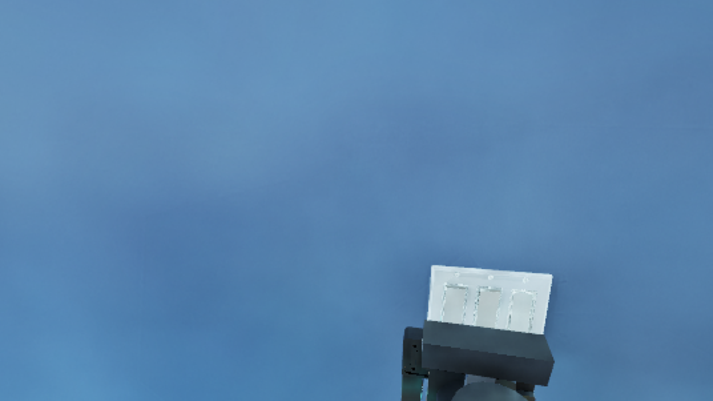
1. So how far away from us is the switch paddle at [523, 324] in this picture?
470mm
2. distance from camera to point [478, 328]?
261mm
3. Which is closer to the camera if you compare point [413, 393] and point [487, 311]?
Point [413, 393]
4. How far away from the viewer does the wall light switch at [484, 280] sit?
469mm
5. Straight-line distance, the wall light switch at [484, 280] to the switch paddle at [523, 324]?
83mm
